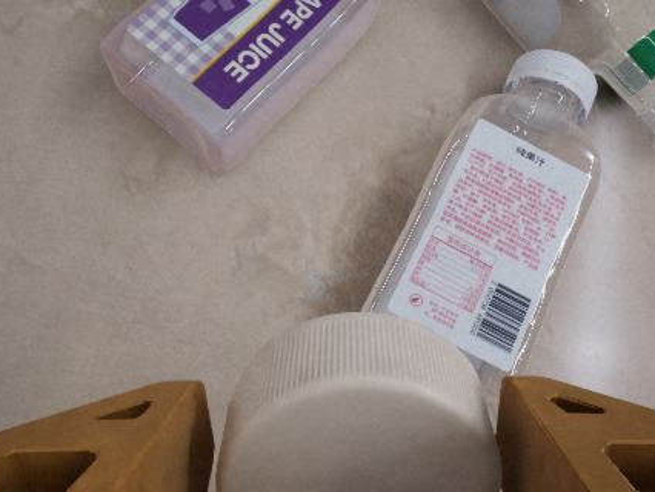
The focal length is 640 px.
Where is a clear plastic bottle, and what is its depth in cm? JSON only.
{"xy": [483, 232], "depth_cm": 25.5}
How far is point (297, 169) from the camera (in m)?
0.292
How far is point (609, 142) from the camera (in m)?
0.323
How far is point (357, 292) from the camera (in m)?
0.282
